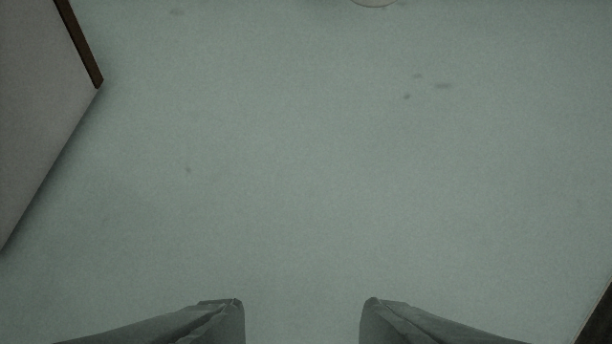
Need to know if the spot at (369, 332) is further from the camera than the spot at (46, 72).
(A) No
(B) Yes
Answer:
(A) No
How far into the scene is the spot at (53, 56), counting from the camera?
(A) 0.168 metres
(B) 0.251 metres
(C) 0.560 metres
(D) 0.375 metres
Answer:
(A) 0.168 metres
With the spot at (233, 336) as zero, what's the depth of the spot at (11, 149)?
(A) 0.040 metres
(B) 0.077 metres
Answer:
(B) 0.077 metres
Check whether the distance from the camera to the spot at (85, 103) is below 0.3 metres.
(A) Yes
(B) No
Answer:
(A) Yes
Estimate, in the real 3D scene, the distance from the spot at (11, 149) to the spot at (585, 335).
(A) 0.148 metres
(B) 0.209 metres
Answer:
(A) 0.148 metres
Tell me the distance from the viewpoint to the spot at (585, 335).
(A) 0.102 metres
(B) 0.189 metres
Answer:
(B) 0.189 metres
